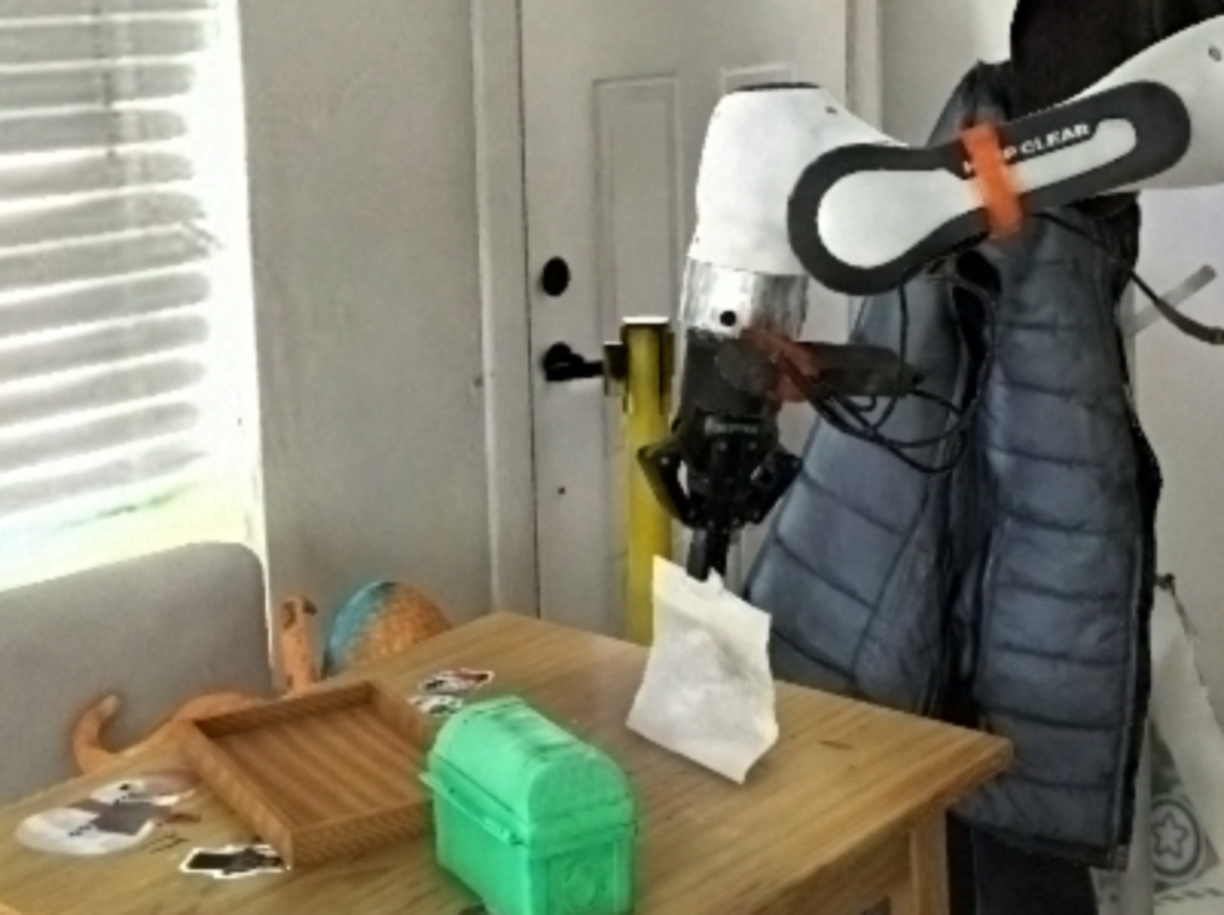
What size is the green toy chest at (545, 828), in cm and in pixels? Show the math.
Actual size ≈ 16.5 cm
Opposite edges: (440, 731), (634, 911)
Size in pixels = sqrt((634 - 440)^2 + (911 - 731)^2) = 265 px
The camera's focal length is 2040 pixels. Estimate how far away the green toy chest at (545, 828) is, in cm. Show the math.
Distance = focal length * actual size / size in pixels = 2040 * 16.5 / 265 = 127.0 cm
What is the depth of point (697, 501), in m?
1.472
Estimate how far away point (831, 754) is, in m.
1.474
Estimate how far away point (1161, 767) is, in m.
1.990
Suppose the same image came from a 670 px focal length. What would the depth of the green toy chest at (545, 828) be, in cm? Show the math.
Distance = focal length * actual size / size in pixels = 670 * 16.5 / 265 = 41.7 cm
